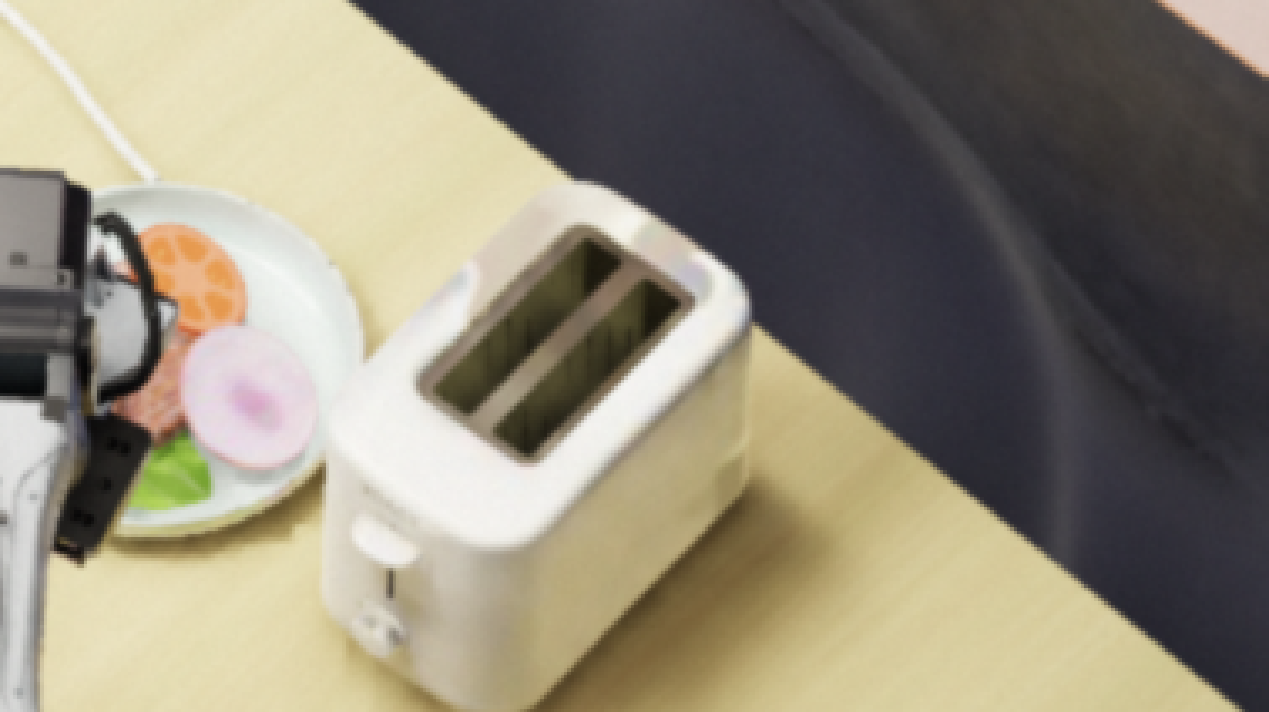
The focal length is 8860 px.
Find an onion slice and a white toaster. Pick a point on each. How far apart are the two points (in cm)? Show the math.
Onion slice: pixel (266, 404), depth ≈ 450.4 cm
White toaster: pixel (495, 408), depth ≈ 432.2 cm
Gap in the image plane ≈ 10.6 cm
Depth gap = 450.4 - 432.2 = 18.2 cm
Distance = √(gap in the image plane² + depth gap²) = √(10.6² + 18.2²) = 21.1 cm
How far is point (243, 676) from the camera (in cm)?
442.9
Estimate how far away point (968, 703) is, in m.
4.403
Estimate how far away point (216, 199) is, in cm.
456.7
